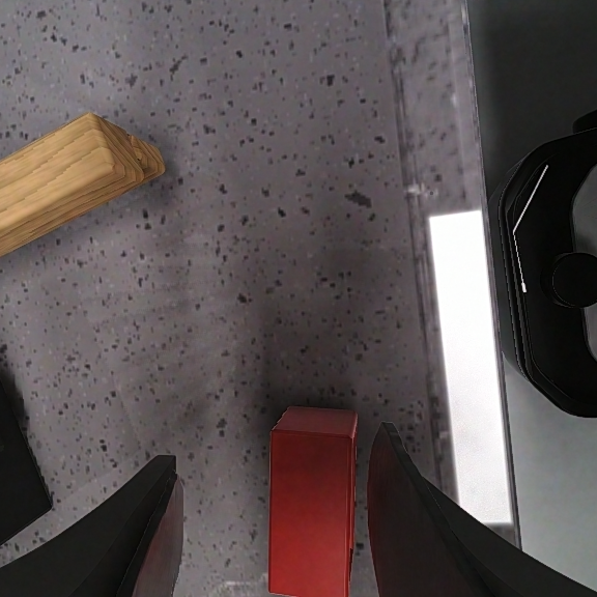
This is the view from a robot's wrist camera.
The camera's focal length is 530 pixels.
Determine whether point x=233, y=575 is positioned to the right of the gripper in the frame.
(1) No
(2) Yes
1
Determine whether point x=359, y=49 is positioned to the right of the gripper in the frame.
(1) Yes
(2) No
1
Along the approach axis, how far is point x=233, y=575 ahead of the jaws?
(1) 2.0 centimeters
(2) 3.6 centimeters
2
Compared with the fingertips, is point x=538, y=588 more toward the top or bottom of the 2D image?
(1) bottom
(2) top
1
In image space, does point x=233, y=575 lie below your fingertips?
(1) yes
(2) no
1
